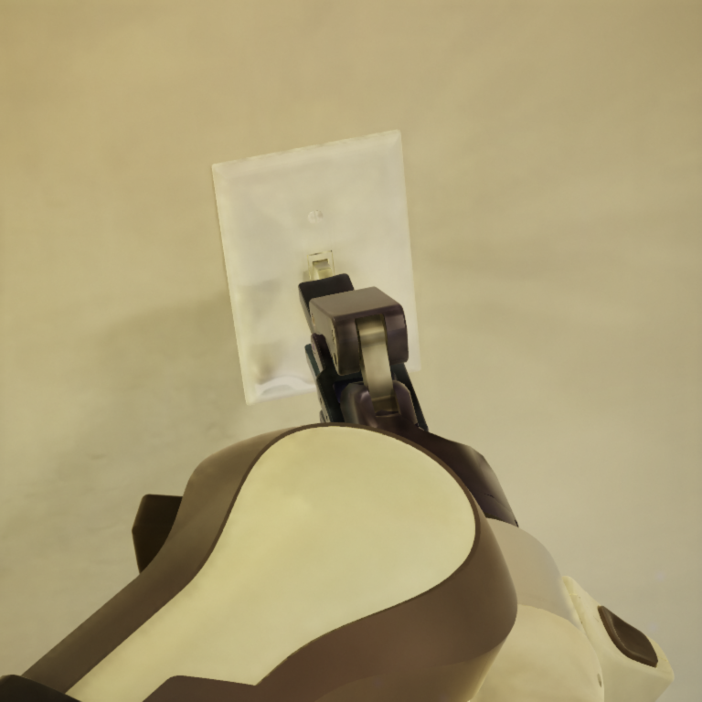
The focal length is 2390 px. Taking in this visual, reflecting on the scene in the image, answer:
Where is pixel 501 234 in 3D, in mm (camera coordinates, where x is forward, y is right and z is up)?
(1040, 65, 51)

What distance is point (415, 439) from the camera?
0.86 metres

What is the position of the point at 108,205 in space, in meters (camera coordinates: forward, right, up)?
(0.989, -0.100, 0.060)

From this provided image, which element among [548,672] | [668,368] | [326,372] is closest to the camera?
[548,672]

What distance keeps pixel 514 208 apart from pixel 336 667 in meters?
0.44

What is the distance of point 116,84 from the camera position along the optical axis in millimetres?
957

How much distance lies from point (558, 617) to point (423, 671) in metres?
0.15

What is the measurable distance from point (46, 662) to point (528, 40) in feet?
1.50

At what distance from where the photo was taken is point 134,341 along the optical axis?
1.03m

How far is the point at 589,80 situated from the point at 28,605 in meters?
0.35

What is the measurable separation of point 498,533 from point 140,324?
26.5cm

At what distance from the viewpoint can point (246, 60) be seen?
0.96 meters

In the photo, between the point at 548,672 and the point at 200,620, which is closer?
the point at 200,620

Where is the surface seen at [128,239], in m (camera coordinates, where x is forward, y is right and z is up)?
(1.000, -0.093, 0.047)

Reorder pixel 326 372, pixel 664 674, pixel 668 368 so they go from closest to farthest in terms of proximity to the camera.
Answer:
pixel 664 674 < pixel 326 372 < pixel 668 368

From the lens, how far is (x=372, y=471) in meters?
0.67

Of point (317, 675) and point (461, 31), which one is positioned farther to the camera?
point (461, 31)

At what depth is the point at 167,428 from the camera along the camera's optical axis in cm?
106.2

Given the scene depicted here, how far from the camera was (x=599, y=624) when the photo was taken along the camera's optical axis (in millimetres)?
834

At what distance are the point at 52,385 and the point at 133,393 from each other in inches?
1.43

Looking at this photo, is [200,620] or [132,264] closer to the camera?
[200,620]

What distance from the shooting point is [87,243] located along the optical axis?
3.272 feet

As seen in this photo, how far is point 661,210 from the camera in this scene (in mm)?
1050
